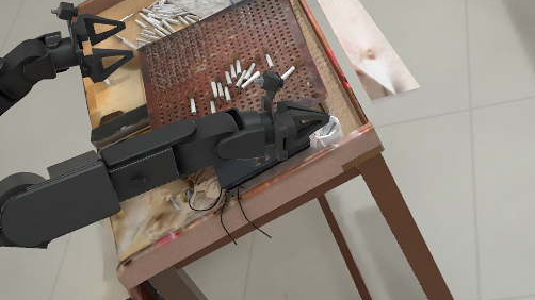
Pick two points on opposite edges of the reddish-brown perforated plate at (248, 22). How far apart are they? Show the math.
True size ~ 32.6 cm
Opposite edges: (148, 109), (307, 44)
Size in pixels = sqrt((307 - 148)**2 + (109 - 44)**2) = 172 px
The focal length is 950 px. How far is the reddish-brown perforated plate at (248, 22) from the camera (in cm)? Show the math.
Depth = focal length * true size / size in pixels = 950 * 32.6 / 172 = 180.1 cm
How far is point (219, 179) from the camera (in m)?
1.631
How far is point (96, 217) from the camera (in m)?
1.404
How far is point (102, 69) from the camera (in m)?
1.785
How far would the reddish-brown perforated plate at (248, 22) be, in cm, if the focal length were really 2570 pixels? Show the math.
Depth = focal length * true size / size in pixels = 2570 * 32.6 / 172 = 487.1 cm
